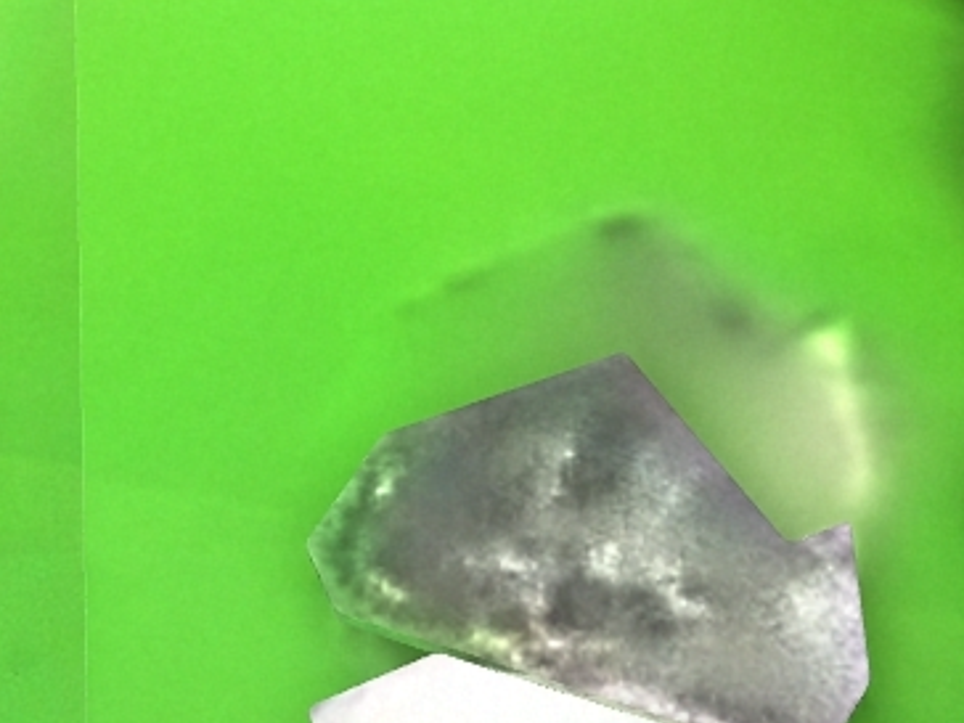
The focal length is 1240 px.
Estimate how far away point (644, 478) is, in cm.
15.6
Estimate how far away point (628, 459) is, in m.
0.157
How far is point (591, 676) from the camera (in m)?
0.142
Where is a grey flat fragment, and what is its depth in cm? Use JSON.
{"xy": [681, 568], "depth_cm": 14.9}
